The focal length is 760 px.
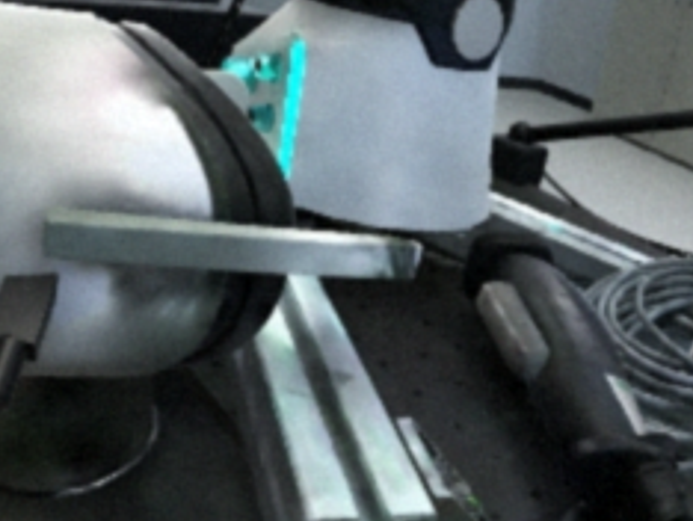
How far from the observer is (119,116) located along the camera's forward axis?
16.1 cm

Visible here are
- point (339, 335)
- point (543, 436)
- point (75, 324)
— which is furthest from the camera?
point (543, 436)

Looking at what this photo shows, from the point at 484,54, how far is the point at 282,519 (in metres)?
0.255

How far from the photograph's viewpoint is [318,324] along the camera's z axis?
0.975 feet

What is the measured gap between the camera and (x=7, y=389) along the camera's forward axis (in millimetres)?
135

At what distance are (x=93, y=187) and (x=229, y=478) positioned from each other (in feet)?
0.518

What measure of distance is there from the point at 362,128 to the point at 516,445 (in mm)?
173

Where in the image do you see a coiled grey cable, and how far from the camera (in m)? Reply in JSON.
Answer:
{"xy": [623, 303], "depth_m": 0.398}

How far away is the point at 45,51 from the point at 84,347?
72 mm

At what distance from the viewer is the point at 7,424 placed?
0.232 m

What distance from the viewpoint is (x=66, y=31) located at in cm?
18.0

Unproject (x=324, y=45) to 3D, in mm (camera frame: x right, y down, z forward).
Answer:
(-10, -108, 374)

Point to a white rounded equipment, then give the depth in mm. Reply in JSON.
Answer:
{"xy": [25, 196], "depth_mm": 150}

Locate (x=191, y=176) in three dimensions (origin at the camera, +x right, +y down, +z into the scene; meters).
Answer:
(-0.034, -0.019, 0.165)

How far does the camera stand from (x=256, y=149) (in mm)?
174

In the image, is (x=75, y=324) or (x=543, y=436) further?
(x=543, y=436)

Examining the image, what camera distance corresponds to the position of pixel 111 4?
2.522ft

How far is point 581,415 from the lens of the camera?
283mm
